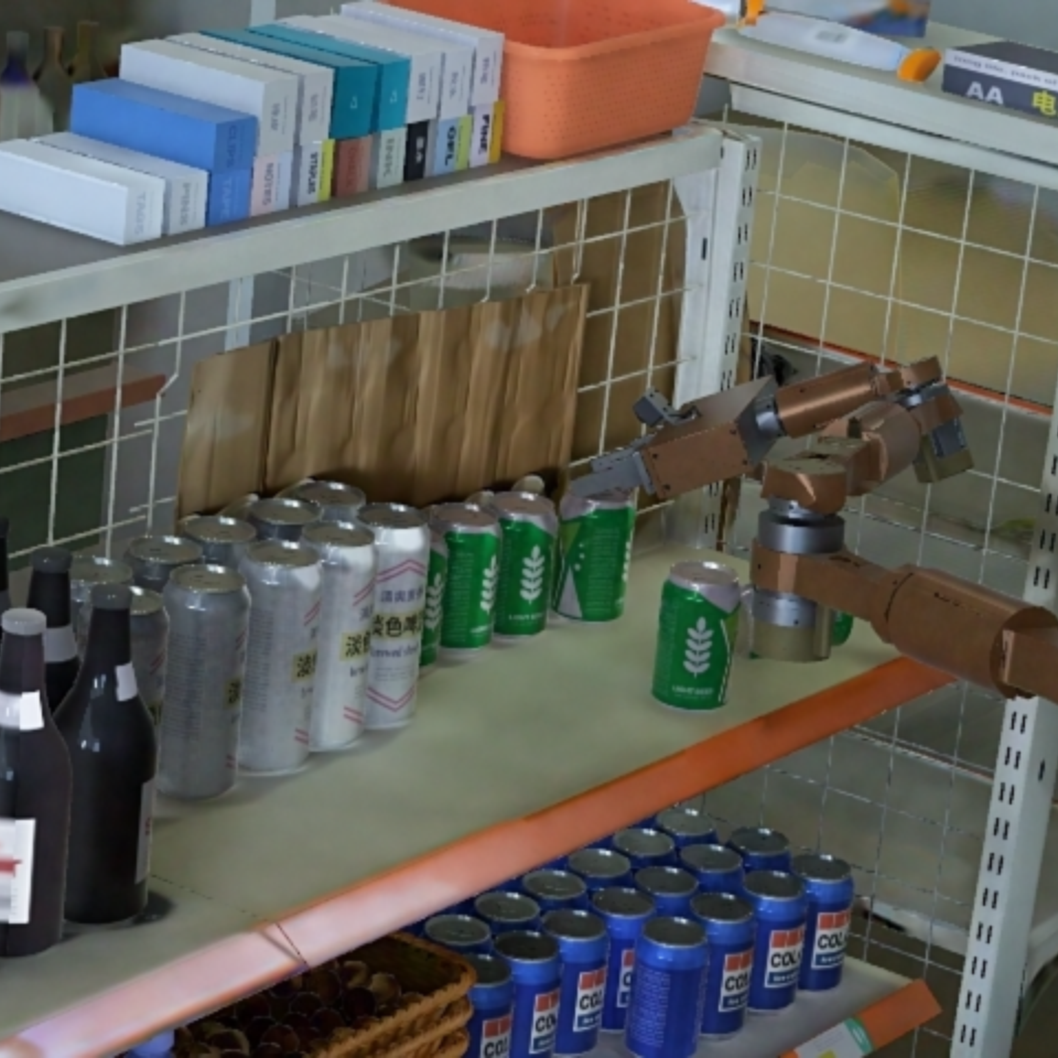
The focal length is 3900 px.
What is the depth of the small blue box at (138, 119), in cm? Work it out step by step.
True size: about 14.9 cm
Endpoints: (73, 102), (255, 151)
Size in the image = sqrt((255 - 73)^2 + (151 - 102)^2) = 188 px
Depth = focal length * true size / size in the image = 3900 * 14.9 / 188 = 309.1 cm
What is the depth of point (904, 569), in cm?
273.5
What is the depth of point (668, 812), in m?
3.462
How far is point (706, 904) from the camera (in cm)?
328.4
